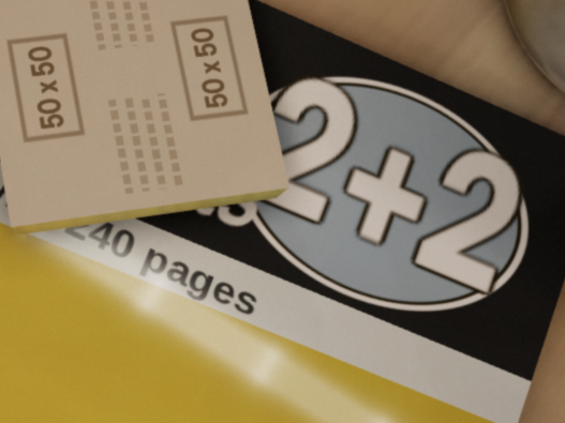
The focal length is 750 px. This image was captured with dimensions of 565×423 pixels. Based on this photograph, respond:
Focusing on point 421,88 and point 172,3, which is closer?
point 172,3

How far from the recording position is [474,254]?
158 mm

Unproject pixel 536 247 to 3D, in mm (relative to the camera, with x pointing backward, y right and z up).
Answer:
(-161, 53, -8)

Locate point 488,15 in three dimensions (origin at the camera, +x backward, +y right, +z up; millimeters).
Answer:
(-178, 47, 45)

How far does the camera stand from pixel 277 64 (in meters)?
0.155

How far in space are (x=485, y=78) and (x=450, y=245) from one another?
4.3 centimetres

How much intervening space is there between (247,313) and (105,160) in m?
0.041

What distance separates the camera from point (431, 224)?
157mm

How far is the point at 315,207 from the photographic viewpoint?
0.500 ft

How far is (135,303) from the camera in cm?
14.2

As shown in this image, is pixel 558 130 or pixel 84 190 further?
pixel 558 130

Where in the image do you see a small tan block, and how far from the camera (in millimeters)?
(105,80), 135 millimeters

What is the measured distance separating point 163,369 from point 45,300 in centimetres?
2.6

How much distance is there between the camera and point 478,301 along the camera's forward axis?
0.514 feet

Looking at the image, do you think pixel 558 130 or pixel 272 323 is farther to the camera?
pixel 558 130

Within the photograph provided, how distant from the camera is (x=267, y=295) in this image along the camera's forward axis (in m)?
0.148

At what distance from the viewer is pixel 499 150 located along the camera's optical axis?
0.533 ft

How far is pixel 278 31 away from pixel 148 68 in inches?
1.26
